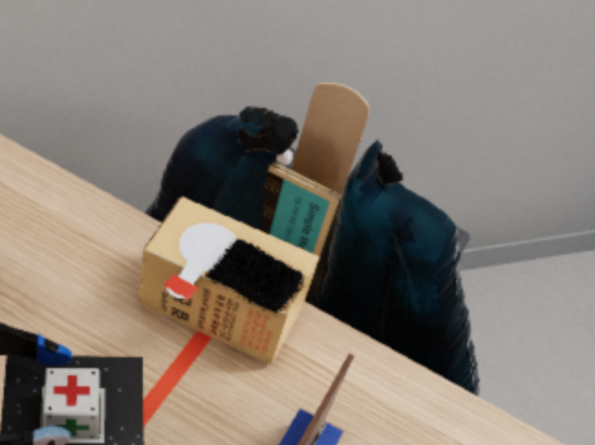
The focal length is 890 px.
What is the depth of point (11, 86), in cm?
137.5
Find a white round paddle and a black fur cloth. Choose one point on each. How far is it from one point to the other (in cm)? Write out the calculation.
White round paddle: at (194, 244), depth ≈ 97.2 cm
Black fur cloth: at (249, 282), depth ≈ 93.9 cm
Difference in the image plane ≈ 7.2 cm
Depth difference = 97.2 - 93.9 = 3.3 cm
Total distance = √(difference in the image plane² + depth difference²) = √(7.2² + 3.3²) = 7.9 cm
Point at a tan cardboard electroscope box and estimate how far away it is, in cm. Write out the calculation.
Position in the image: (259, 330)
Edge pixels: (148, 243), (299, 313)
Size in pixels = √((299 - 148)² + (313 - 243)²) = 166 px
Actual size ≈ 18.6 cm
Distance from the camera = focal length × actual size / size in pixels = 890 × 18.6 / 166 = 99.7 cm
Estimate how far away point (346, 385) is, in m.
1.01
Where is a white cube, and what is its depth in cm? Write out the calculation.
Position in the image: (64, 407)
Edge pixels: (43, 403), (98, 403)
Size in pixels = 98 - 43 = 55 px
Actual size ≈ 4.7 cm
Distance from the camera = focal length × actual size / size in pixels = 890 × 4.7 / 55 = 76.1 cm
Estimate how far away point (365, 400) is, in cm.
100.3
